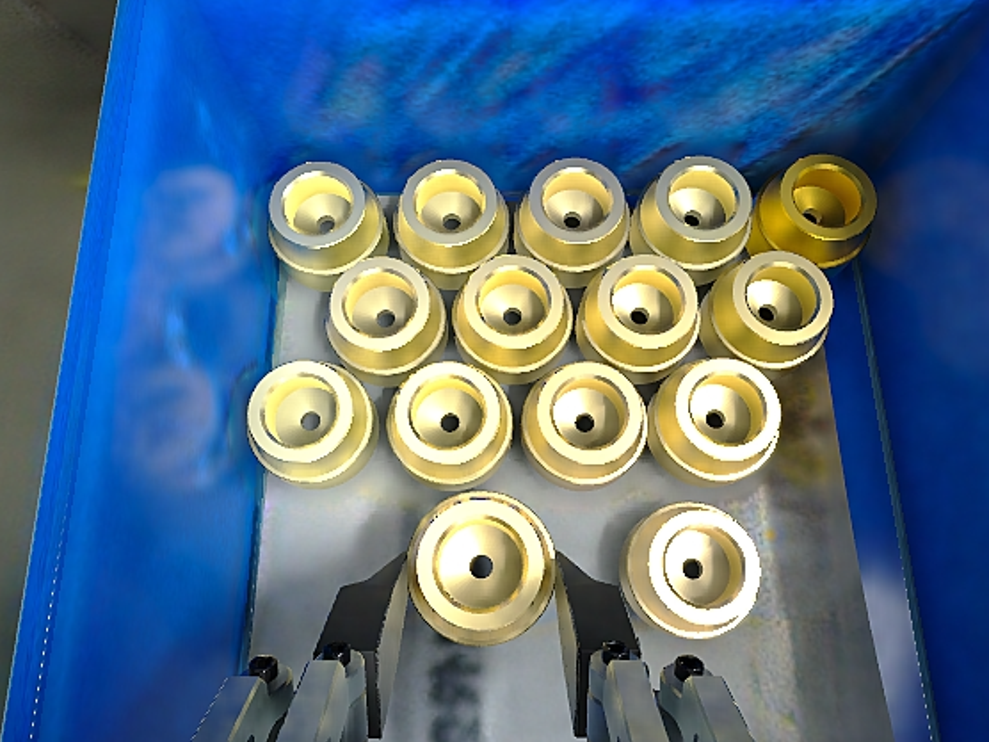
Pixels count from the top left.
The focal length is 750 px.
- farther from lens, the brass ring seen at (447, 596) or the brass fitting seen at (635, 280): The brass fitting.
- the brass ring seen at (447, 596) grasp width: 0.039 m.
